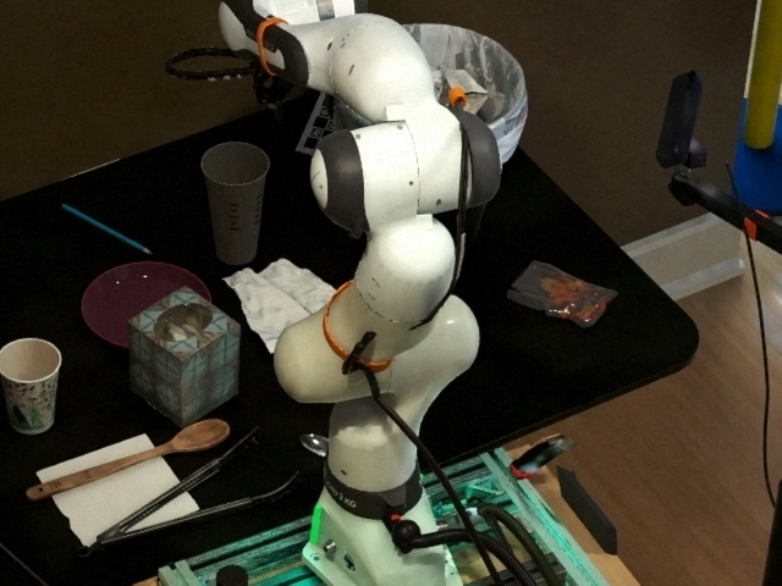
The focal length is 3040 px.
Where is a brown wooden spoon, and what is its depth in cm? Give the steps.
Location: (190, 440)
Endpoints: (25, 494), (229, 426)
Apparent span = √((229 - 25)² + (494 - 426)²) = 215 px
Real span ≈ 30.2 cm
Distance from the camera = focal length × real span / apparent span = 3040 × 30.2 / 215 = 427.0 cm
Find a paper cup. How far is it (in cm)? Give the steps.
Location: (20, 368)
Endpoints: (30, 338), (30, 434)
Apparent span = 434 - 338 = 96 px
Real span ≈ 13.4 cm
Distance from the camera = focal length × real span / apparent span = 3040 × 13.4 / 96 = 424.3 cm
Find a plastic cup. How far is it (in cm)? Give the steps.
Location: (235, 198)
Endpoints: (220, 259), (238, 141)
Apparent span = √((238 - 220)² + (259 - 141)²) = 119 px
Real span ≈ 18.2 cm
Distance from the camera = focal length × real span / apparent span = 3040 × 18.2 / 119 = 464.9 cm
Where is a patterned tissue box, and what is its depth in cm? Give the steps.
Location: (182, 383)
Endpoints: (151, 305), (217, 407)
Apparent span = √((217 - 151)² + (407 - 305)²) = 121 px
Real span ≈ 17.3 cm
Distance from the camera = focal length × real span / apparent span = 3040 × 17.3 / 121 = 434.6 cm
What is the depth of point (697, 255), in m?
5.561
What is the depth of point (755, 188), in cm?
575.4
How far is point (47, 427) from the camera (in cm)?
421.1
